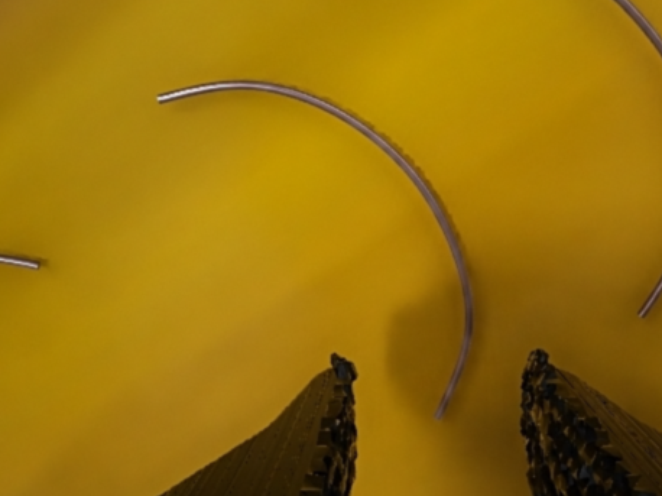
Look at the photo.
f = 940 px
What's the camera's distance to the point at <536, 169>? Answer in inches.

6.0

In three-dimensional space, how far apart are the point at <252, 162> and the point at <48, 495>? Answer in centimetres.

8.4

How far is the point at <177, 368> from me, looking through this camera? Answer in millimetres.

173

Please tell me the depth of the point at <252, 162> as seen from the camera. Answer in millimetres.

154

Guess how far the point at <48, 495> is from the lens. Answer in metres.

0.189

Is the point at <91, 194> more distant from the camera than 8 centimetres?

Yes.

